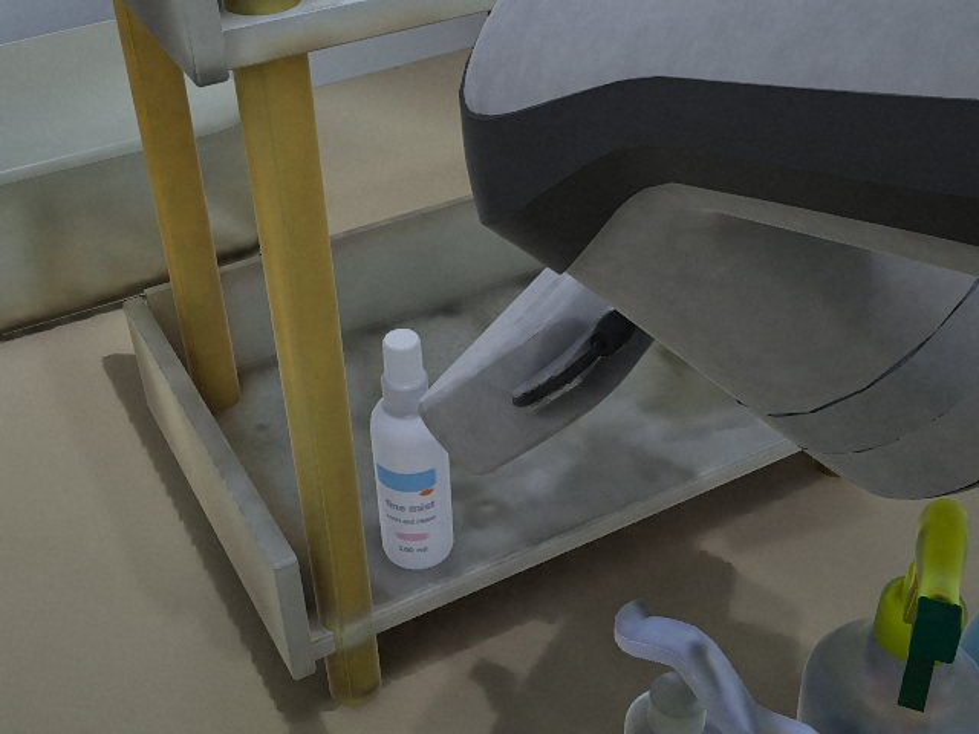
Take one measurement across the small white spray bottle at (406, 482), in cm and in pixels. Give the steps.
Actual span ≈ 3.6 cm
Endpoints: (376, 486), (449, 478)
Apparent span = √((449 - 376)² + (486 - 478)²) = 73 px
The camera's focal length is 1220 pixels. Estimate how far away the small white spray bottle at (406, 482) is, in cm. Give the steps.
Distance from the camera = focal length · actual span / apparent span = 1220 · 3.6 / 73 = 60.2 cm
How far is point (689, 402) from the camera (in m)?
0.728
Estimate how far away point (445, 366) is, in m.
0.762
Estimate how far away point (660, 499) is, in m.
0.669
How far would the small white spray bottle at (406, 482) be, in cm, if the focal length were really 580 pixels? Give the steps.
Distance from the camera = focal length · actual span / apparent span = 580 · 3.6 / 73 = 28.6 cm
